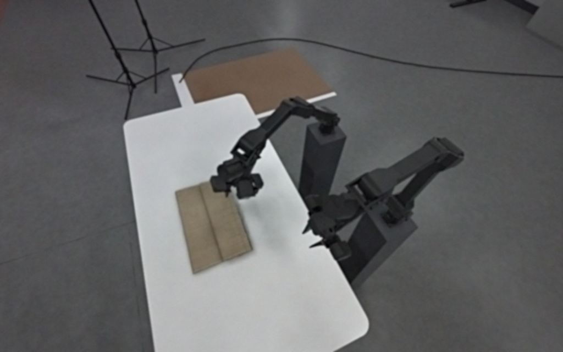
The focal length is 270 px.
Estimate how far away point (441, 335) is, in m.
1.495
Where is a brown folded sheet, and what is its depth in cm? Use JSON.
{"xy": [216, 218], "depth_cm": 98.0}
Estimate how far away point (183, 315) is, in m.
0.814
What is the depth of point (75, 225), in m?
1.840
